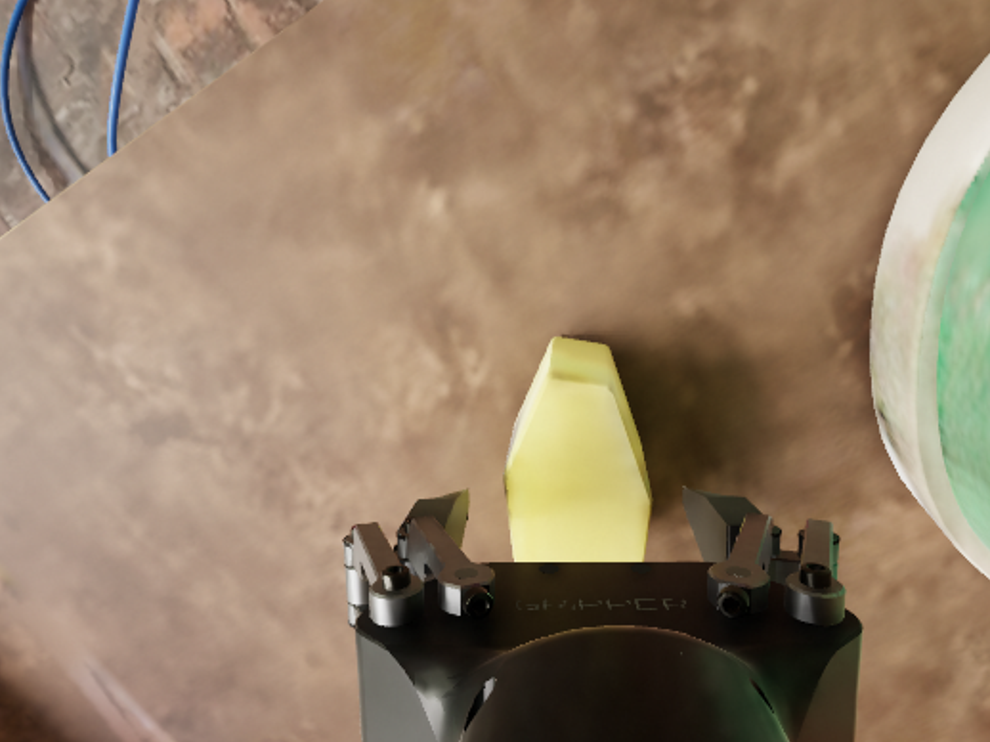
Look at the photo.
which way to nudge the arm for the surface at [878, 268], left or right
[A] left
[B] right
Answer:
B
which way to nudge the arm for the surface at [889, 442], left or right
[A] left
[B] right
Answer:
B
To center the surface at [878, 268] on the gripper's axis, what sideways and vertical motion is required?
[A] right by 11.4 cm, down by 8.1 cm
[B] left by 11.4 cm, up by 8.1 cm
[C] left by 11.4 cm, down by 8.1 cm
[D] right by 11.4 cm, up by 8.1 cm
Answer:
D
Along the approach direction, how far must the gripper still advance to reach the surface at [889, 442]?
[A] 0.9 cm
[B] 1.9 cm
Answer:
B
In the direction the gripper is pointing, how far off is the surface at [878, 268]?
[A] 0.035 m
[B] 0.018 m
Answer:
B
